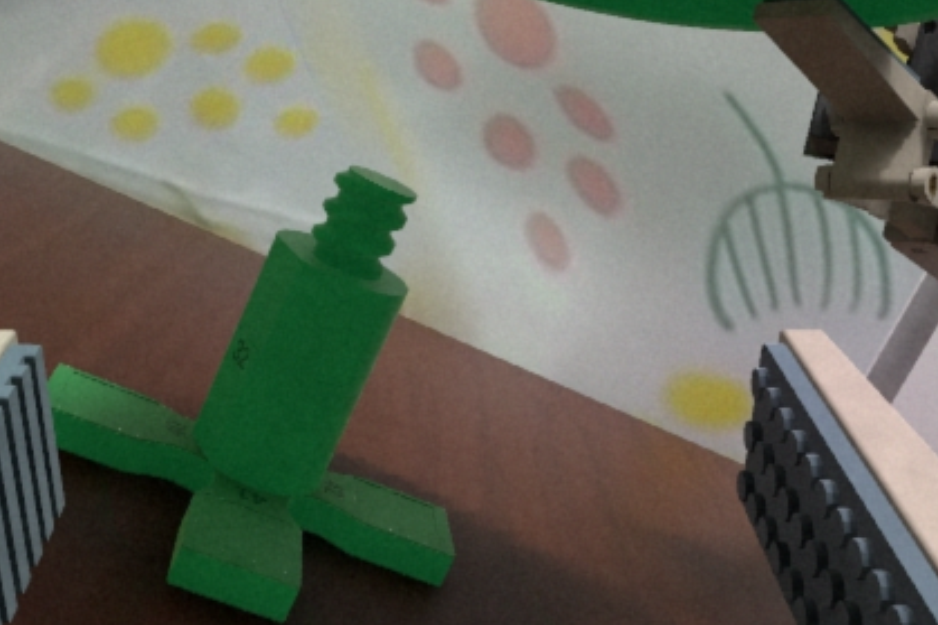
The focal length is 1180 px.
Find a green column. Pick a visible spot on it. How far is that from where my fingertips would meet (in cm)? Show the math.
Where the fingertips would meet: at (399, 376), depth ≈ 13.1 cm
Green column: at (305, 305), depth ≈ 32.6 cm
Forward = object depth - fingertip depth = 32.6 - 13.1 = 19.5 cm
Right of the fingertips ≈ -2.7 cm
Down from the fingertips ≈ -0.9 cm
Distance = sqrt(forward^2 + right^2 + down^2) = sqrt(19.5^2 + (-2.7)^2 + (-0.9)^2) = 19.7 cm
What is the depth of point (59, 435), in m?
0.337
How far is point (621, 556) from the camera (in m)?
0.449
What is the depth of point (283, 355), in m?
0.329
